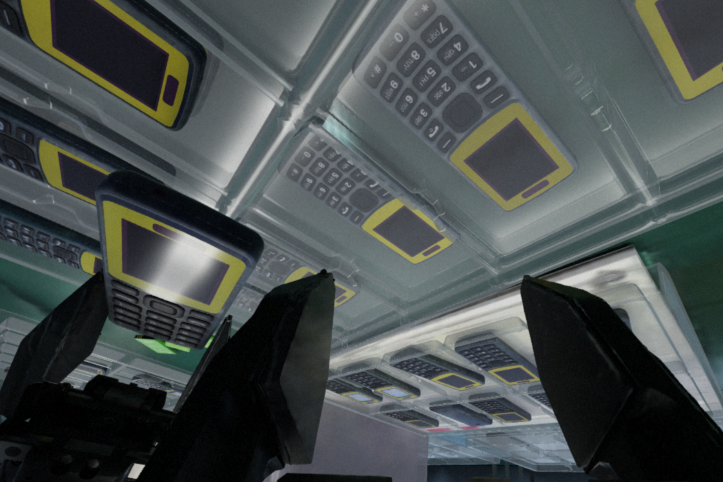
Query: 10 centimetres forward along the gripper axis — would that still leave it short of pixel x=713, y=325? Return a boolean.
Result: True
Query: how far are the fingertips from pixel x=66, y=228?
Result: The fingertips are 31 centimetres from pixel x=66, y=228.
Query: From the tips of the fingers, how far forward along the approach axis is pixel x=112, y=280?
Result: Looks like 2 centimetres.
Query: Does the end effector need a leftward or rightward shift to align with pixel x=713, y=325?
Result: It's right for pixel x=713, y=325.
